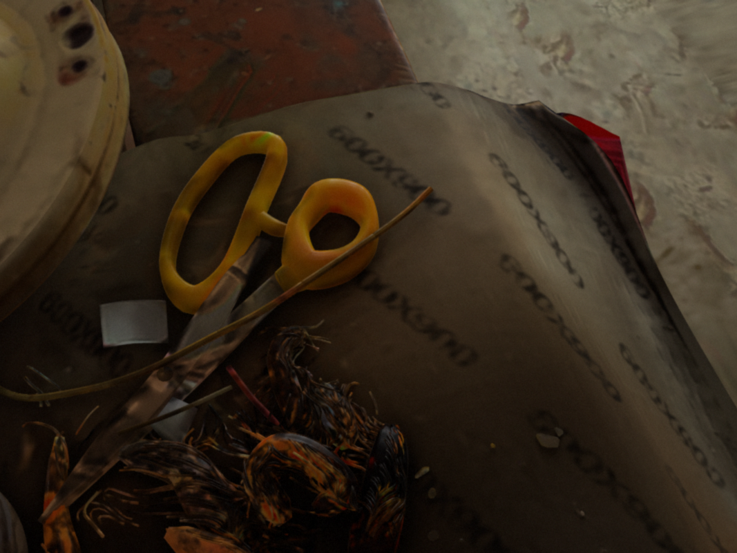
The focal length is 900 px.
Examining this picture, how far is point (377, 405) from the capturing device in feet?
1.116

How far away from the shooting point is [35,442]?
345mm

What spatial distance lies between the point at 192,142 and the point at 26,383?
13.8cm

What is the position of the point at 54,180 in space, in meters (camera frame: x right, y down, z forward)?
(-0.112, -0.034, 0.322)

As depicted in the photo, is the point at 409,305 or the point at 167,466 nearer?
the point at 167,466

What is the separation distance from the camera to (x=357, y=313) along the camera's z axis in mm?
365

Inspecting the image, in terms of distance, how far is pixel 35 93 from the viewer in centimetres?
34.7

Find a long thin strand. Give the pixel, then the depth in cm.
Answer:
[400,215], 38.0 cm

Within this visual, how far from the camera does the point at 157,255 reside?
394mm

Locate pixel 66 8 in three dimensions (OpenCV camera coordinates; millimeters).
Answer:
(-123, -109, 367)

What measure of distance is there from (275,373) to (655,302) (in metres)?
0.203

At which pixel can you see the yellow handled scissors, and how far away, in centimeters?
(296, 251), 37.2 centimeters

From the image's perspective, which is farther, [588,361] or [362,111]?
[362,111]

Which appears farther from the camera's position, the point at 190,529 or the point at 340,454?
the point at 340,454

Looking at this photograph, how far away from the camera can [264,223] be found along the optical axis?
387mm

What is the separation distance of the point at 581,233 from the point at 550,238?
2.9 centimetres

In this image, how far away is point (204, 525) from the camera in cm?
31.1

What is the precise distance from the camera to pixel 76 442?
0.345m

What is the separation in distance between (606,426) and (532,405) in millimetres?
29
